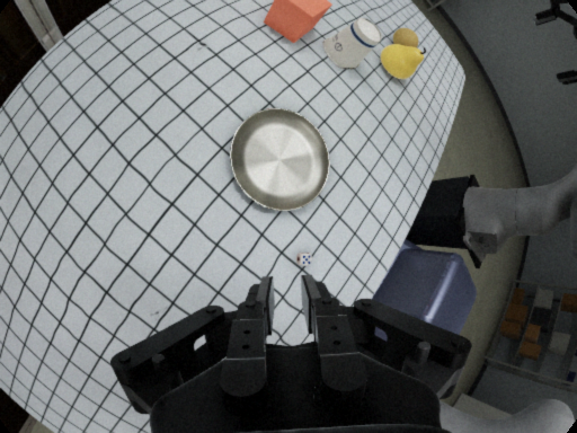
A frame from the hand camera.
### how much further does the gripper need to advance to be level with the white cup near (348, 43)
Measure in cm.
20 cm

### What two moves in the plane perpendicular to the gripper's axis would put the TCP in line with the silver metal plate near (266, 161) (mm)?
Left 23 mm / up 98 mm

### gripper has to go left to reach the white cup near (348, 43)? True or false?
False

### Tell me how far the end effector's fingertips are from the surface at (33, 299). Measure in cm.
34 cm

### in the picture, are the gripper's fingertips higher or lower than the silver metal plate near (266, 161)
Lower

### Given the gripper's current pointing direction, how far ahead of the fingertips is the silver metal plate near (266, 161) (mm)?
174 mm

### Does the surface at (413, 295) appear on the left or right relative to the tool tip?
Right

